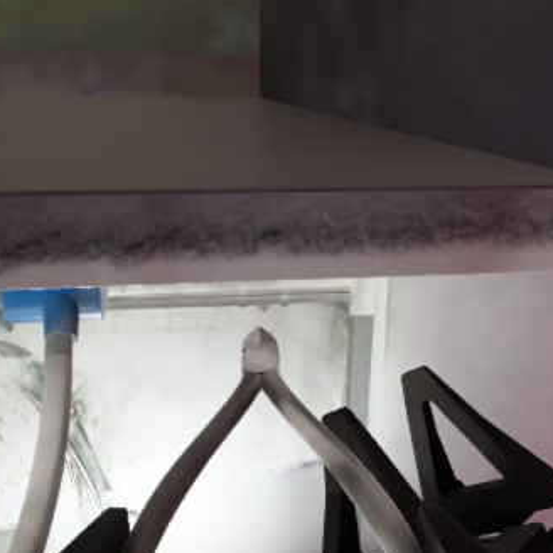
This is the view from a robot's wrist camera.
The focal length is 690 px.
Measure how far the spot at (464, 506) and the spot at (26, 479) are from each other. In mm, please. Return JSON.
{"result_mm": 295}
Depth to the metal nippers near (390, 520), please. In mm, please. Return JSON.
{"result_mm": 106}
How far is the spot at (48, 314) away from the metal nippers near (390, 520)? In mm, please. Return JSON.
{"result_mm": 152}
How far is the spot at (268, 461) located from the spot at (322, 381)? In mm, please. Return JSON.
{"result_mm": 70}
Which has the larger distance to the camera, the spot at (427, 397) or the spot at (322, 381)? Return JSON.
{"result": "spot at (322, 381)"}
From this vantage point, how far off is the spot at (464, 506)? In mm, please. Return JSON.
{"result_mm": 308}
